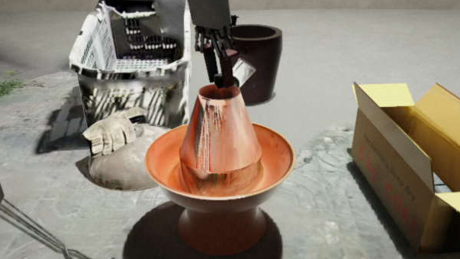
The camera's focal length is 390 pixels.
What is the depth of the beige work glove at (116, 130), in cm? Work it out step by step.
True span: about 18.2 cm
Edges: (89, 145), (145, 115)
Span in pixels = sqrt((145 - 89)^2 + (145 - 115)^2) = 64 px
Distance from the camera = focal length * true span / span in pixels = 390 * 18.2 / 64 = 110.9 cm
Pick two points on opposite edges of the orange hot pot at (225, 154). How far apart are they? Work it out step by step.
True span: about 31.1 cm
Edges: (174, 128), (265, 218)
Span in pixels = sqrt((265 - 174)^2 + (218 - 128)^2) = 128 px
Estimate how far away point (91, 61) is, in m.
1.319
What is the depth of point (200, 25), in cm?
73.0
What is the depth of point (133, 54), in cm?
168.1
